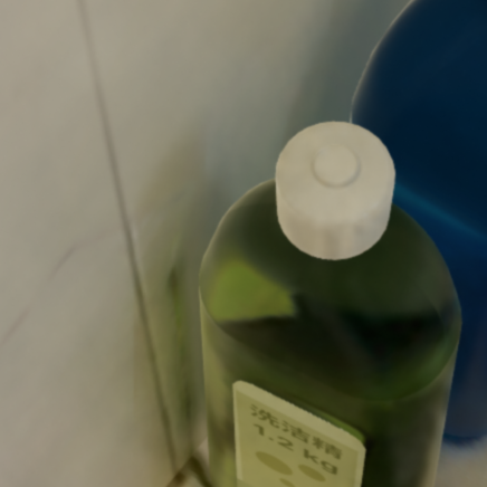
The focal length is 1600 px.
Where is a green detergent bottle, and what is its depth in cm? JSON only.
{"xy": [279, 382], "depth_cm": 48.0}
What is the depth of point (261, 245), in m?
0.437
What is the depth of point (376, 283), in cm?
42.9
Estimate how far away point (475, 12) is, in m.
0.452
